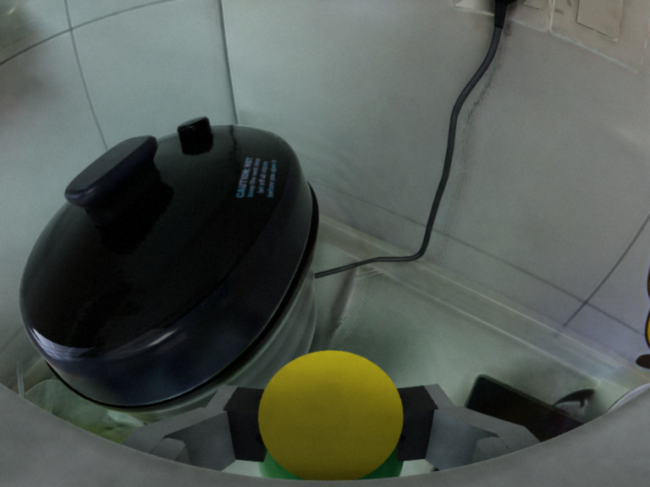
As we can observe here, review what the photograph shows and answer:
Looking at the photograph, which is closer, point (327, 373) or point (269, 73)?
point (327, 373)

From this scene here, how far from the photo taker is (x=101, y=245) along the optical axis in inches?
6.15

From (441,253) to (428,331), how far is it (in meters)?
0.109

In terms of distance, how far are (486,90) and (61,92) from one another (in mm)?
462

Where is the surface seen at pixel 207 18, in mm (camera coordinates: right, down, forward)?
(-173, -332, 319)

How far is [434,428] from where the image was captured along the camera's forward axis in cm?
6.2

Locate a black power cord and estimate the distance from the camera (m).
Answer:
(455, 112), 0.219 m

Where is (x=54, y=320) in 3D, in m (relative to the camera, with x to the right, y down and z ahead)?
(-0.168, 0.048, 0.123)

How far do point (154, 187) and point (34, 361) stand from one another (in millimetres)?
393

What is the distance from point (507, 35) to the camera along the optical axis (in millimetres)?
178

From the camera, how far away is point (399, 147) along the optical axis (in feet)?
1.068

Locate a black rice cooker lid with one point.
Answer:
(162, 216)

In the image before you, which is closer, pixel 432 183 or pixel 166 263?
pixel 166 263

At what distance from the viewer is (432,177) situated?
322 mm

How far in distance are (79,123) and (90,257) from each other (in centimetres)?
23.6

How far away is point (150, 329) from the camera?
0.125 meters

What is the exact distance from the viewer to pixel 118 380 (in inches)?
4.62

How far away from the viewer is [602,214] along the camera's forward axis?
0.676 ft

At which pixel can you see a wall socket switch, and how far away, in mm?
[567,21], 130 mm

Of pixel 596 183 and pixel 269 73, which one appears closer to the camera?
pixel 596 183
